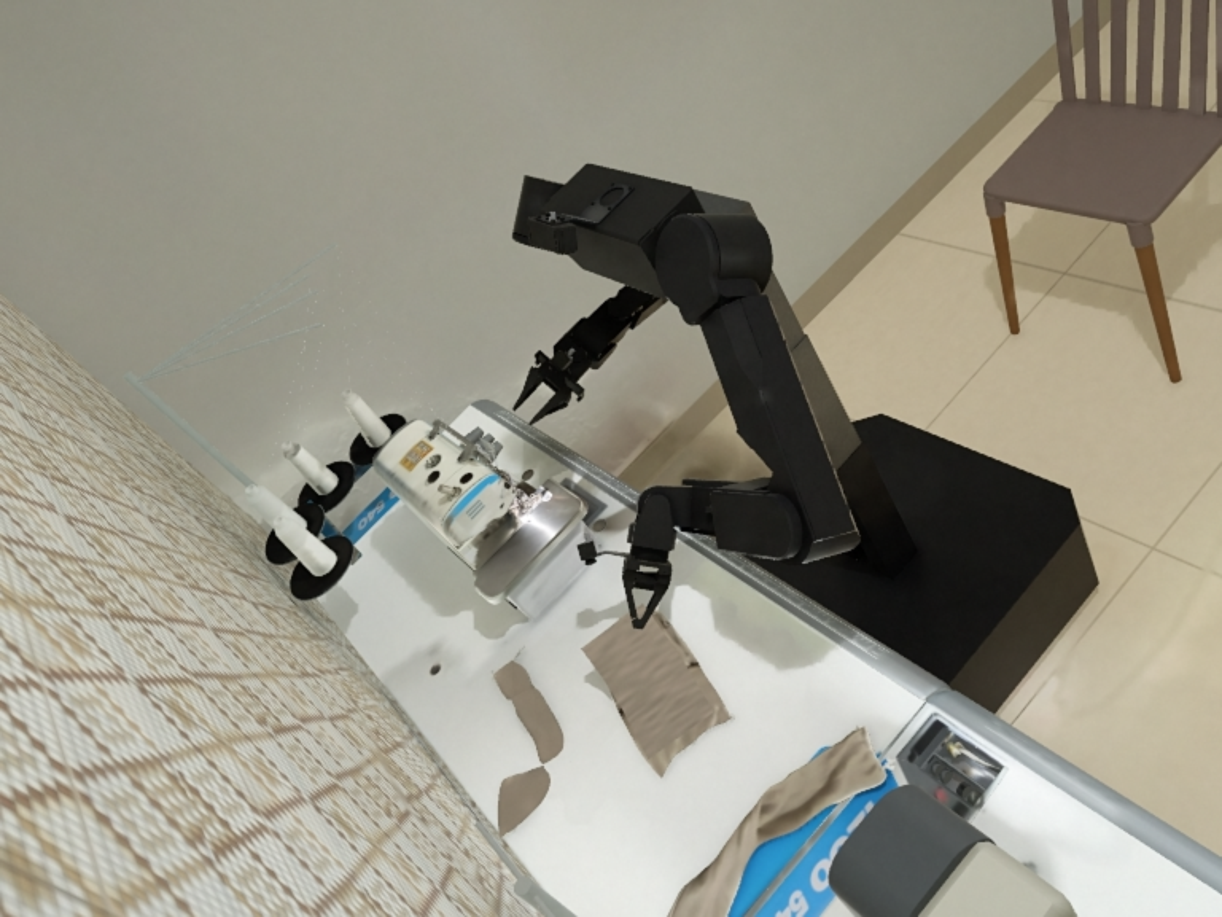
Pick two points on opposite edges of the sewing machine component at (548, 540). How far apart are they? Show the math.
Actual span ~ 19.7 cm
Edge pixels: (507, 597), (580, 498)
Apparent span = sqrt((580 - 507)**2 + (597 - 498)**2) = 123 px
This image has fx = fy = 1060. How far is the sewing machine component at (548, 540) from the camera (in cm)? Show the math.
Distance from the camera = focal length * actual span / apparent span = 1060 * 19.7 / 123 = 169.8 cm
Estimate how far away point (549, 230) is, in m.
1.454
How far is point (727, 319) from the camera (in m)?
1.345
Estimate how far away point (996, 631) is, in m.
1.970
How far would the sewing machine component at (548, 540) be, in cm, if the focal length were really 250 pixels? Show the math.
Distance from the camera = focal length * actual span / apparent span = 250 * 19.7 / 123 = 40.0 cm
